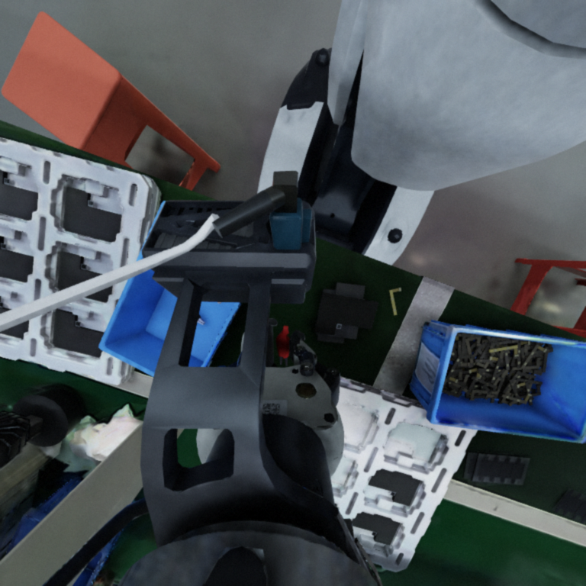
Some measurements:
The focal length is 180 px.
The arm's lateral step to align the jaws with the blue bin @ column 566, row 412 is fifteen inches right.
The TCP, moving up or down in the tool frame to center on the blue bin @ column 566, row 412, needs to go five inches down.
